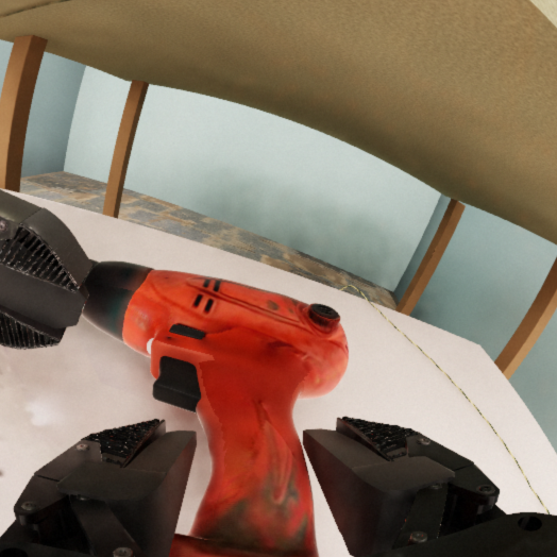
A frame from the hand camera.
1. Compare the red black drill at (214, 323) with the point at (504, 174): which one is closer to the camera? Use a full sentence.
Measured from the camera, the closer of the red black drill at (214, 323) and the point at (504, 174) is the red black drill at (214, 323).
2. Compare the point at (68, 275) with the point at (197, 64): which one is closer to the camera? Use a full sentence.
Measured from the camera, the closer of the point at (68, 275) and the point at (197, 64) is the point at (68, 275).
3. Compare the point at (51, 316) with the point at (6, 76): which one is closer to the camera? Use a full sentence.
Measured from the camera, the closer of the point at (51, 316) and the point at (6, 76) is the point at (51, 316).
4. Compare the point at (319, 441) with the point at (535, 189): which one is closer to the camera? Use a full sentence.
Measured from the camera, the closer of the point at (319, 441) and the point at (535, 189) is the point at (319, 441).
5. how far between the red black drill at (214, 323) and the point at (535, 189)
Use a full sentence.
A string stretched from the red black drill at (214, 323) to the point at (535, 189) would measure 619 millimetres.
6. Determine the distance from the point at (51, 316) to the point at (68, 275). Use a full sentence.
The direct distance between the point at (51, 316) and the point at (68, 275) works out to 33 millimetres.
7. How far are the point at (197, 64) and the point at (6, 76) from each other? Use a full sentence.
The straight-line distance between the point at (197, 64) and the point at (6, 76) is 457 millimetres.
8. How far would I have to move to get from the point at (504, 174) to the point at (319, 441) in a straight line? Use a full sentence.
The distance from the point at (504, 174) to the point at (319, 441) is 631 millimetres.
